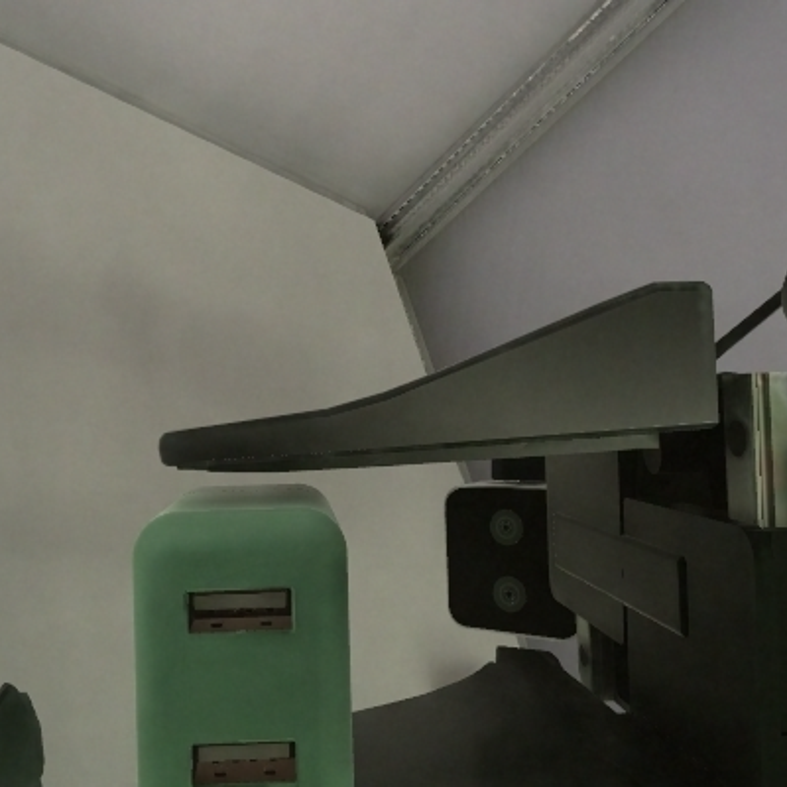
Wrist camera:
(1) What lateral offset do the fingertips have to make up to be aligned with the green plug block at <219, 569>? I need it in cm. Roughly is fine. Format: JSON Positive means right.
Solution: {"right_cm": -2}
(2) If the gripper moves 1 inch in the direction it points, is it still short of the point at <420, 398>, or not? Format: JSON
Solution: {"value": true}
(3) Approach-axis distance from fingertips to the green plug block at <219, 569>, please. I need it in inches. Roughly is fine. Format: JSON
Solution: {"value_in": 1}
